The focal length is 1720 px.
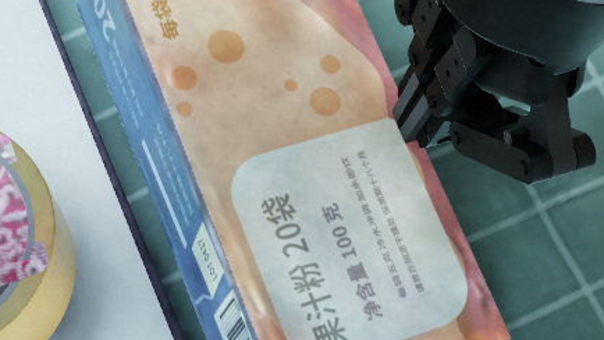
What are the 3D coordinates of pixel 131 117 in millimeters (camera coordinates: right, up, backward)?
(-67, 21, -675)

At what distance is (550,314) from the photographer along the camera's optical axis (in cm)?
69.4

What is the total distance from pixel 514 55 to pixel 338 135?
11.5 cm

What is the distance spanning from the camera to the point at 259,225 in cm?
63.4

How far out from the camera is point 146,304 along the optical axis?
69.1 cm

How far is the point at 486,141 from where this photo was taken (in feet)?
1.95

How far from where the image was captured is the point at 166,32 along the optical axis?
0.66m

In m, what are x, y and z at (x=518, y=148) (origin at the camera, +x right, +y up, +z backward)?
(0.072, 0.007, -0.575)

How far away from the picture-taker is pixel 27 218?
0.64 metres

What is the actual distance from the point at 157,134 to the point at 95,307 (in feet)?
0.27

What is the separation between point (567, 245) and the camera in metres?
0.70

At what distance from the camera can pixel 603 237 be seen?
2.306ft

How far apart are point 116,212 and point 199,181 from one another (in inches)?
3.15

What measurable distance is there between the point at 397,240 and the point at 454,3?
0.14m
